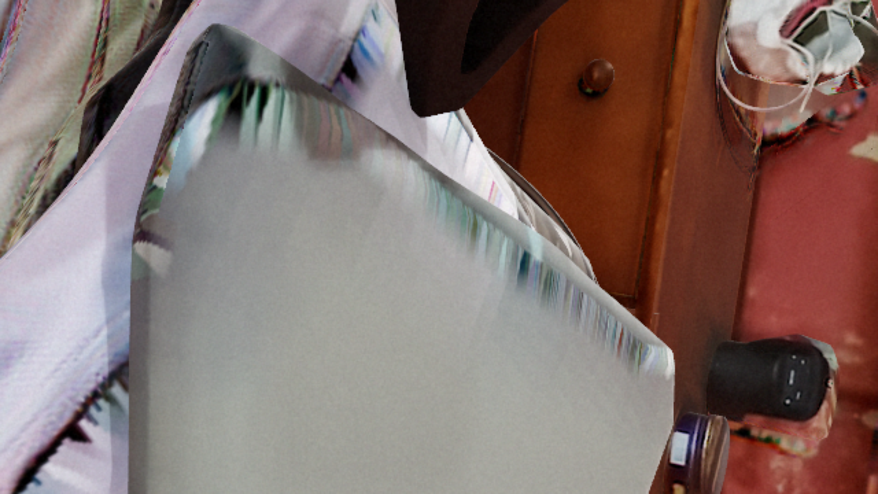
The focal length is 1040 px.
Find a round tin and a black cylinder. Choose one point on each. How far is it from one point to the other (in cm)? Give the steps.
Round tin: pixel (692, 438), depth ≈ 119.6 cm
Black cylinder: pixel (786, 393), depth ≈ 128.4 cm
Difference in the image plane ≈ 14.4 cm
Depth difference = 128.4 - 119.6 = 8.8 cm
Total distance = sqrt(difference in the image plane^2 + depth difference^2) = sqrt(14.4^2 + 8.8^2) = 16.9 cm
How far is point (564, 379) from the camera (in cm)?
29.0
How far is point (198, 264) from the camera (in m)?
0.18
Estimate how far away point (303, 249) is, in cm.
19.7
